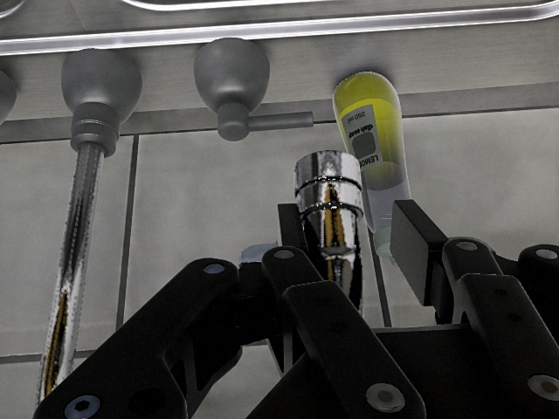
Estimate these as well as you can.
### What depth would a depth sensor at the camera report for the faucet handle at (241, 126)?
Options: 10.5 centimetres | 18.9 centimetres | 34.0 centimetres
34.0 centimetres

### How far off is point (296, 317) from the faucet handle at (241, 126)?
Options: 26.0 centimetres | 55.8 centimetres | 120.1 centimetres
26.0 centimetres

### Is point (237, 284) at a shallower depth than point (454, 165)?
Options: No | Yes
Yes

### camera to point (270, 310) distance pls
Options: 8.0 centimetres | 12.2 centimetres | 5.3 centimetres
12.2 centimetres

### I'd like to know the distance between point (237, 284) and point (507, 301).
Options: 6.0 centimetres | 2.9 centimetres
6.0 centimetres

